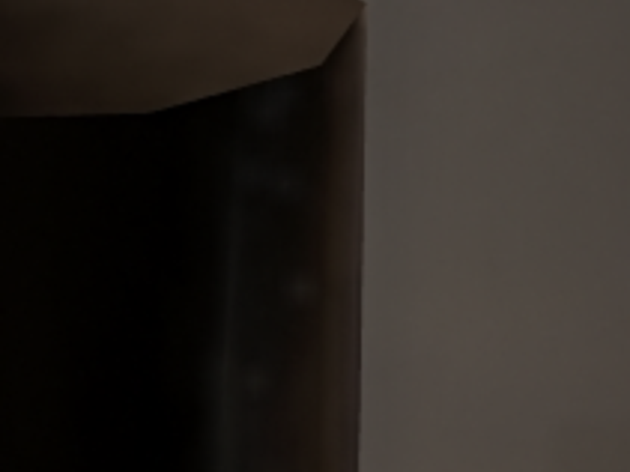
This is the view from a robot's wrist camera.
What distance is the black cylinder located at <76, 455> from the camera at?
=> About 9.7 centimetres
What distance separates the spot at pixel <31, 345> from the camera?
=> About 9.5 centimetres
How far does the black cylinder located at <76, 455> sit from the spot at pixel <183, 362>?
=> About 0.6 centimetres
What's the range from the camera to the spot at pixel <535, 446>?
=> About 14.7 centimetres
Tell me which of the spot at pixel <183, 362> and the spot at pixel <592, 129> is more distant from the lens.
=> The spot at pixel <592, 129>
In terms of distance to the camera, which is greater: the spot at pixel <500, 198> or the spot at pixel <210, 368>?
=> The spot at pixel <500, 198>
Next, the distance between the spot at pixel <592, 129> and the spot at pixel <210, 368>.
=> About 4.8 centimetres
